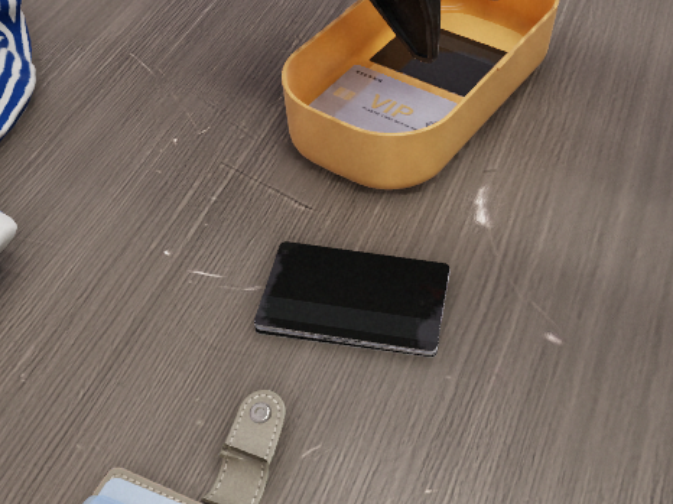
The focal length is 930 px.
### What is the distance between the surface at (162, 6) and the black credit card at (415, 295), measured point to point? No need to be exact.
About 0.31 m.

### What is the distance between the surface at (627, 484) and the surface at (432, 16), measured point to point? No need to be exact.
About 0.23 m.

### What is the distance between the surface at (289, 59) and the surface at (68, 465), measured point to point? No need to be exact.
About 0.24 m.

